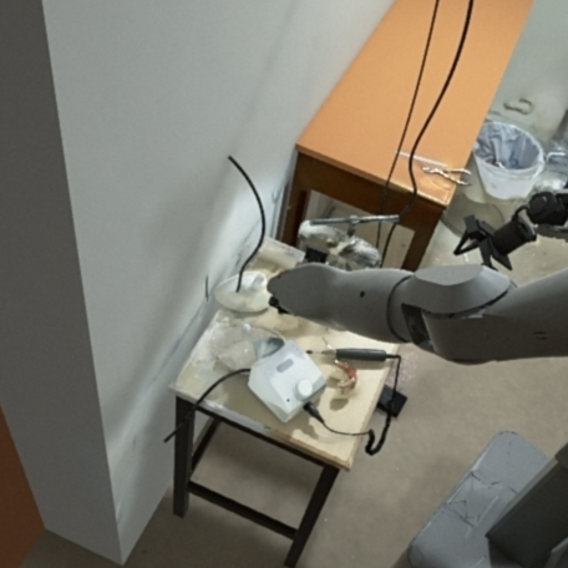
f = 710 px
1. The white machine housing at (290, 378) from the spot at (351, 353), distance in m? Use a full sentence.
The white machine housing at (290, 378) and the spot at (351, 353) are 0.18 meters apart.
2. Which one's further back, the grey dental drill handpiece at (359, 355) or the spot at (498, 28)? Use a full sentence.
Measured from the camera, the farther of the grey dental drill handpiece at (359, 355) and the spot at (498, 28) is the spot at (498, 28).
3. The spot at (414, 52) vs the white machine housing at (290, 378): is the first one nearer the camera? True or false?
false
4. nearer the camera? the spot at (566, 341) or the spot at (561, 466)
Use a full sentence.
Of the spot at (566, 341) and the spot at (561, 466), the camera is closer to the spot at (566, 341).
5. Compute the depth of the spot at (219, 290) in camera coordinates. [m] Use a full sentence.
Relative to the camera, the spot at (219, 290) sits at a depth of 1.52 meters.
